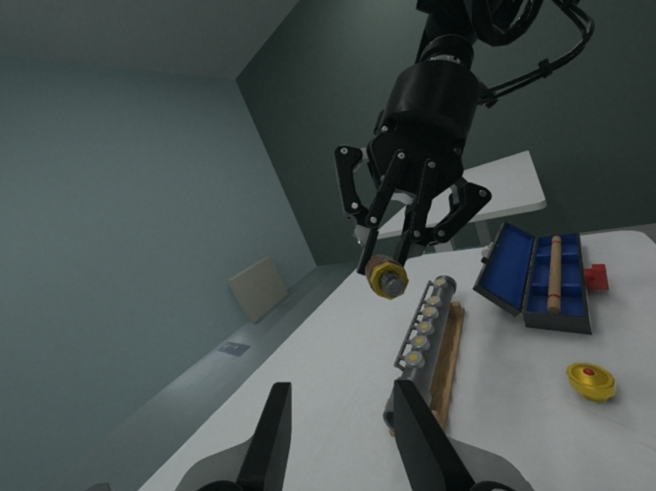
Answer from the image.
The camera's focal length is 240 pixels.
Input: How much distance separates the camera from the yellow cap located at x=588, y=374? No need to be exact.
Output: 0.23 metres
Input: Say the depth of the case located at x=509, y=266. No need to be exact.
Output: 0.41 metres
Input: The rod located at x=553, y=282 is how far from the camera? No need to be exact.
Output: 0.35 metres
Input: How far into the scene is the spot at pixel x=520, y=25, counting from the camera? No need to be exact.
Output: 0.19 metres
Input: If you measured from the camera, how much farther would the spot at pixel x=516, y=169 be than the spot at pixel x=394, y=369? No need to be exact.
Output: 0.84 metres
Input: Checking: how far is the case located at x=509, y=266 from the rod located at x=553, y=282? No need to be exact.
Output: 0.07 metres
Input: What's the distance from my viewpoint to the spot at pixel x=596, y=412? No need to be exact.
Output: 0.22 metres
